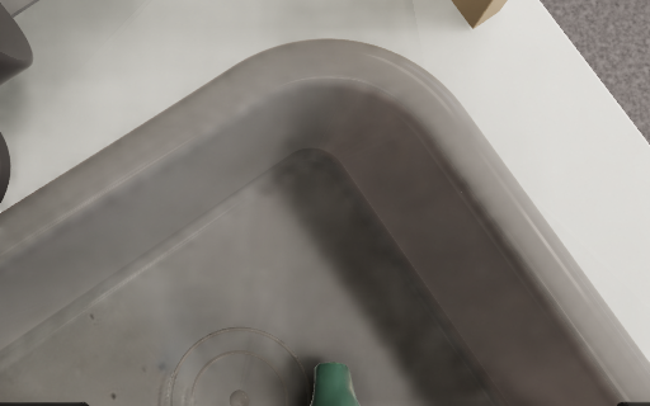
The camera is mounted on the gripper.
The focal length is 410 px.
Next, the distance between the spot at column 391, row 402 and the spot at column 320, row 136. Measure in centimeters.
11 cm.
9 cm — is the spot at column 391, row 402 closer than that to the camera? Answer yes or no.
No.
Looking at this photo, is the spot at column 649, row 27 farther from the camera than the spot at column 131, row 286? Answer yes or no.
Yes.
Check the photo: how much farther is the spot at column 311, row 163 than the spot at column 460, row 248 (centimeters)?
5 cm.
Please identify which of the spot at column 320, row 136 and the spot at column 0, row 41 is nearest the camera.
The spot at column 0, row 41.
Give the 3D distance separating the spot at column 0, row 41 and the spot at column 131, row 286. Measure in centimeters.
12 cm.
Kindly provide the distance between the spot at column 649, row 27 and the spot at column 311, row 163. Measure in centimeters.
90 cm.
